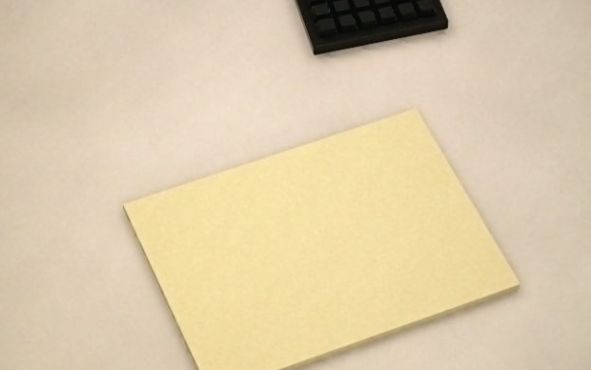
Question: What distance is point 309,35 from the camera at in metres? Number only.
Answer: 1.91

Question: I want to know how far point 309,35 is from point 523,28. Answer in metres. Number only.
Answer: 0.20

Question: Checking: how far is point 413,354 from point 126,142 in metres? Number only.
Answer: 0.34

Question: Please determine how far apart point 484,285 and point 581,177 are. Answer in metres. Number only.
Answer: 0.15

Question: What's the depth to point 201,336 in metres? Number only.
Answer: 1.71

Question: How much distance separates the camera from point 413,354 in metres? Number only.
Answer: 1.71

